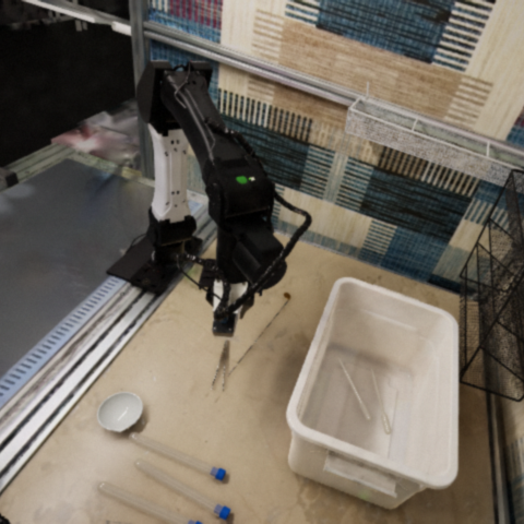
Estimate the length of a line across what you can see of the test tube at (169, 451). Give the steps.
Physical size ~ 14.8 cm
Edge pixels: (130, 434), (217, 473)
Size in the image = sqrt((217 - 130)**2 + (473 - 434)**2) = 95 px
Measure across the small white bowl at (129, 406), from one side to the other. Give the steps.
Physical size ~ 6.0 cm
Edge pixels: (111, 395), (128, 427)
Size in the image = sqrt((128 - 111)**2 + (427 - 395)**2) = 36 px
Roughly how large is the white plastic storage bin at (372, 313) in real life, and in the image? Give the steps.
Physical size ~ 34.1 cm
Edge pixels: (352, 494), (424, 303)
Size in the image = sqrt((424 - 352)**2 + (494 - 303)**2) = 204 px
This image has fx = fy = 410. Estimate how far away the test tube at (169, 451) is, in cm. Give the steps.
Distance from the camera = focal length * physical size / size in the image = 410 * 14.8 / 95 = 63.9 cm
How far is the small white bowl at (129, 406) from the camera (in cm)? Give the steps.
Distance from the camera = focal length * physical size / size in the image = 410 * 6.0 / 36 = 68.3 cm
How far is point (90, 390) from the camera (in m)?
0.684
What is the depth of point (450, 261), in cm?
111.3
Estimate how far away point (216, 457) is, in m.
0.646
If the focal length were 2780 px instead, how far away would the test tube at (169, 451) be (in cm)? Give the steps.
Distance from the camera = focal length * physical size / size in the image = 2780 * 14.8 / 95 = 433.1 cm
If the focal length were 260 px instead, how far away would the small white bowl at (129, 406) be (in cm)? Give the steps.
Distance from the camera = focal length * physical size / size in the image = 260 * 6.0 / 36 = 43.3 cm
